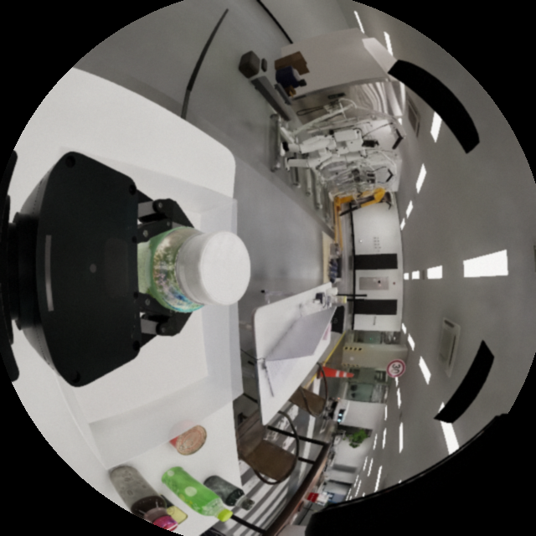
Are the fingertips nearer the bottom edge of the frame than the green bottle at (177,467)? No
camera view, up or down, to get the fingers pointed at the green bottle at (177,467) Down
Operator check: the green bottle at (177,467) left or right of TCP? Left
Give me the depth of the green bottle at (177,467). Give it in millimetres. 210mm
